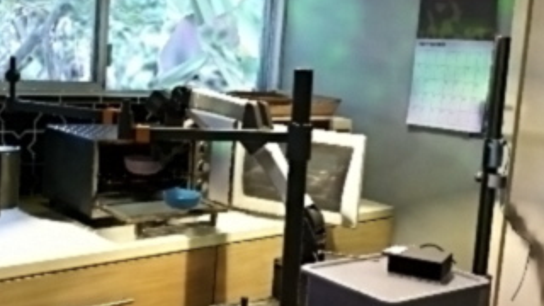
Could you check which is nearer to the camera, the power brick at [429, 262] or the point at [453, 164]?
the power brick at [429, 262]
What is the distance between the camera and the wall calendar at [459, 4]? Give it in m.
about 2.5 m
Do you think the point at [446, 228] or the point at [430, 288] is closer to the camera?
the point at [430, 288]
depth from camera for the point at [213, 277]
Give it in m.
about 2.2 m
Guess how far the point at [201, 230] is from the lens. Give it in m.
about 2.2 m
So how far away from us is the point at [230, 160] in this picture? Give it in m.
about 2.5 m
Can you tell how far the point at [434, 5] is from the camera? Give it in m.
about 2.6 m
